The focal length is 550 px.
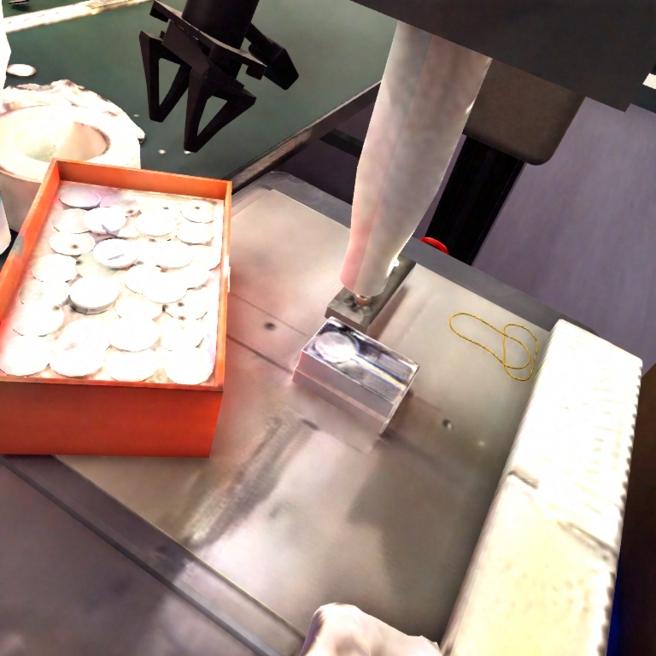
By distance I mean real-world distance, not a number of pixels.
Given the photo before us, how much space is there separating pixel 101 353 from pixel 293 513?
0.14 m

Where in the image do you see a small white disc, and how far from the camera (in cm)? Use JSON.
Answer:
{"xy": [168, 250], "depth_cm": 35.1}

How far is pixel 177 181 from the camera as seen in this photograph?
393mm

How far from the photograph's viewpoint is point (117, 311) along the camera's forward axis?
1.015ft

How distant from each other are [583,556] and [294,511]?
6.58 inches

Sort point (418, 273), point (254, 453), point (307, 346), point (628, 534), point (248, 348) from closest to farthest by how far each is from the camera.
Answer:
point (254, 453)
point (307, 346)
point (248, 348)
point (418, 273)
point (628, 534)

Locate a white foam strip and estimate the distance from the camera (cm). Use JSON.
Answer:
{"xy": [566, 579], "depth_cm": 29.9}

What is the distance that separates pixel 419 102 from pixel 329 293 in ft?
0.75

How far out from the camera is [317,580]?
0.29 meters

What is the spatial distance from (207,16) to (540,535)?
47.4 centimetres

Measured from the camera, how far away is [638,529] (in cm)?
80.4

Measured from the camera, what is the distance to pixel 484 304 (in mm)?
481

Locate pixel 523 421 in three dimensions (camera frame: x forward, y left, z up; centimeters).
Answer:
(38.5, -13.8, -6.6)

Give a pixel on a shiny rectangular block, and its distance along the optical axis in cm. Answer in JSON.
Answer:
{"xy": [336, 377], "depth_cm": 35.8}

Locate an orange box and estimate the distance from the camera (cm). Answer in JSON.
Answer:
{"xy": [97, 410], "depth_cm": 27.6}

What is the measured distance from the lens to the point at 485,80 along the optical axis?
69.9 centimetres

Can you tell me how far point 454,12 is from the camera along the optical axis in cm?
15.4

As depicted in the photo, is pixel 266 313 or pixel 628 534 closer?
pixel 266 313

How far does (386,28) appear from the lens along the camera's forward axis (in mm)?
1061

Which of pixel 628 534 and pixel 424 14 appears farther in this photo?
pixel 628 534

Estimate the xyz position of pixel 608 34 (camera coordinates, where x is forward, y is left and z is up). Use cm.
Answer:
(14.0, -7.2, 7.5)
